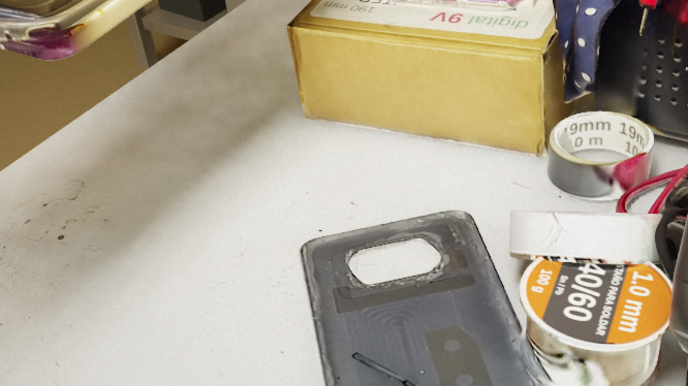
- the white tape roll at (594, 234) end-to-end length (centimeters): 5
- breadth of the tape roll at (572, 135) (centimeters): 4
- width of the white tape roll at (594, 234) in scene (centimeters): 2
